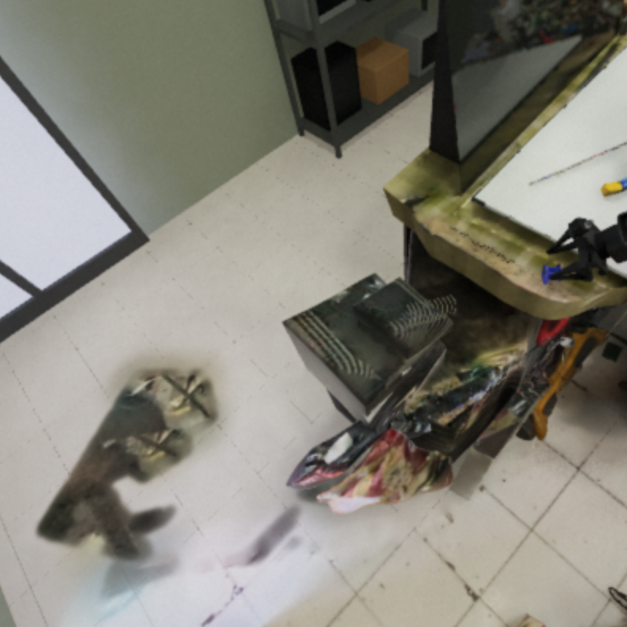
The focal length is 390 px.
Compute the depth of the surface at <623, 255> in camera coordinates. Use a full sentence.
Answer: The surface at <623, 255> has a depth from the camera of 68.1 cm.
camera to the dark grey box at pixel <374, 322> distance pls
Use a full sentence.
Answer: Looking through the camera, the dark grey box at pixel <374, 322> is about 99.0 cm away.
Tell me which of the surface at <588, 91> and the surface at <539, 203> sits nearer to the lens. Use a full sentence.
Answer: Out of the surface at <588, 91> and the surface at <539, 203>, closest to the camera is the surface at <539, 203>.
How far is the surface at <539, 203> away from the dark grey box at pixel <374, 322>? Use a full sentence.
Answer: From the surface at <539, 203> to the dark grey box at pixel <374, 322> it is 49.4 cm.
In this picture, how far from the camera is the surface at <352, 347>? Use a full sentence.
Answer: From the lens, the surface at <352, 347> is about 104.2 cm away.
